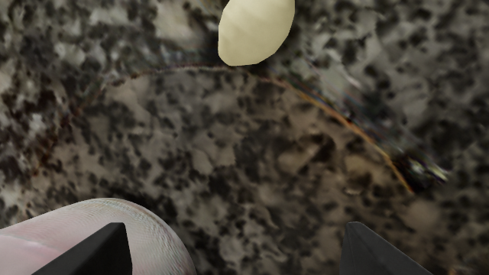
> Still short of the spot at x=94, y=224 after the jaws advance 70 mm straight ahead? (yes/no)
no
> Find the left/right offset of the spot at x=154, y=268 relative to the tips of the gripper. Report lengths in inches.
1.3 in left
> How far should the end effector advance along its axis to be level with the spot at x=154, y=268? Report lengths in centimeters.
4.5 cm
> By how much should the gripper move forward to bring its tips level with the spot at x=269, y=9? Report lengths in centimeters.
6.9 cm
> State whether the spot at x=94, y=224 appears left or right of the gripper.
left
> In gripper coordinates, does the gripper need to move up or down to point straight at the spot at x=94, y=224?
down
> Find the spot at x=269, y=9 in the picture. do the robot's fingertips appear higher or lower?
lower
